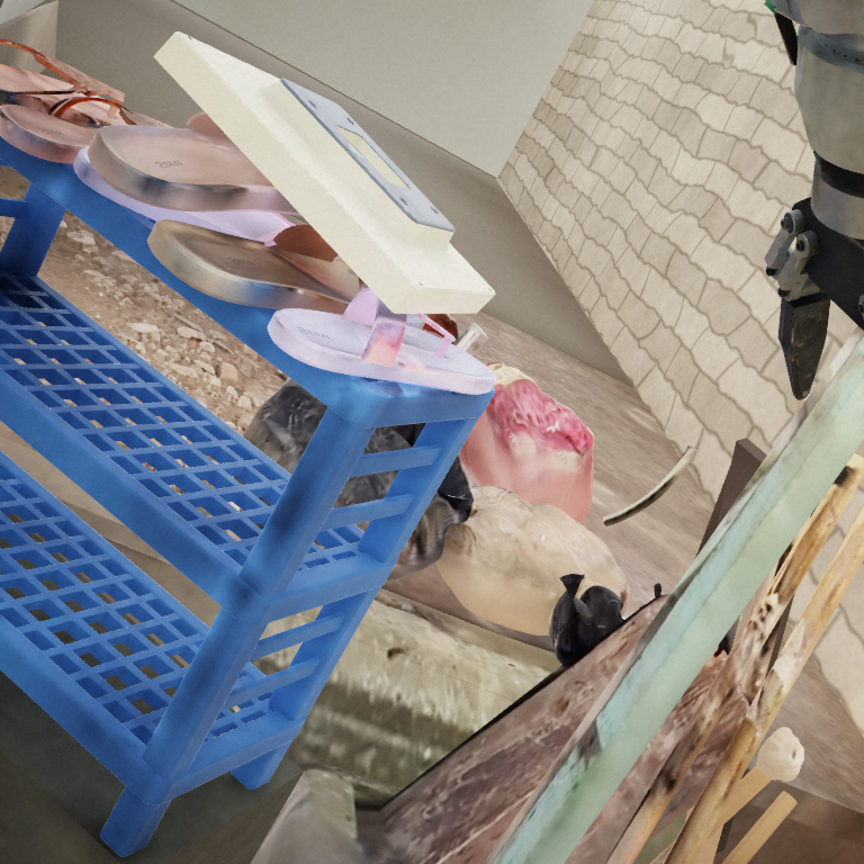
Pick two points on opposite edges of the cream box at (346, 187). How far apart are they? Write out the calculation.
Actual size ≈ 21.7 cm
Edge pixels: (217, 49), (464, 313)
Size in the image = √((464 - 217)² + (313 - 49)²) = 362 px
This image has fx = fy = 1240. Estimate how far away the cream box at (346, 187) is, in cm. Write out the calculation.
Depth = focal length · actual size / size in the image = 1240 · 21.7 / 362 = 74.3 cm
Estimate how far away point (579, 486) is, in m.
1.39
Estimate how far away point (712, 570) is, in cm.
81.2
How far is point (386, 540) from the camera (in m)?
0.85
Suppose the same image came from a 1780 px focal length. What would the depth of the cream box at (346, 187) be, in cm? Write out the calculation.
Depth = focal length · actual size / size in the image = 1780 · 21.7 / 362 = 106.7 cm
